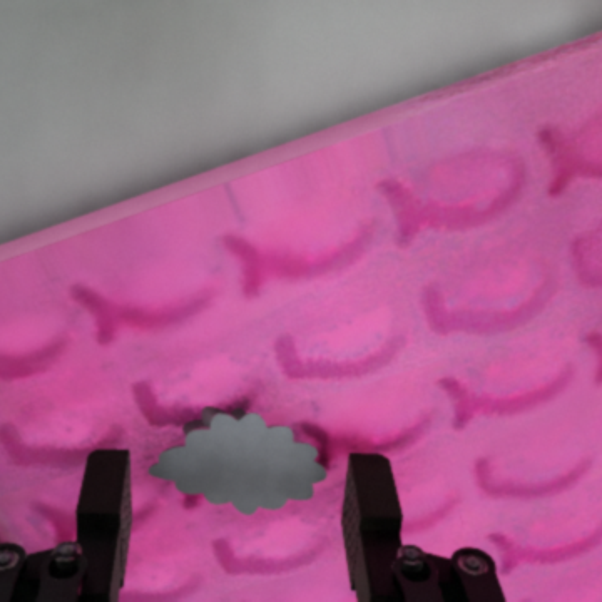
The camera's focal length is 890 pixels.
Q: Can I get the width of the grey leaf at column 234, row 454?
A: 1.2 in.
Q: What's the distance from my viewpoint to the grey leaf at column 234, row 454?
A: 7.1 in.
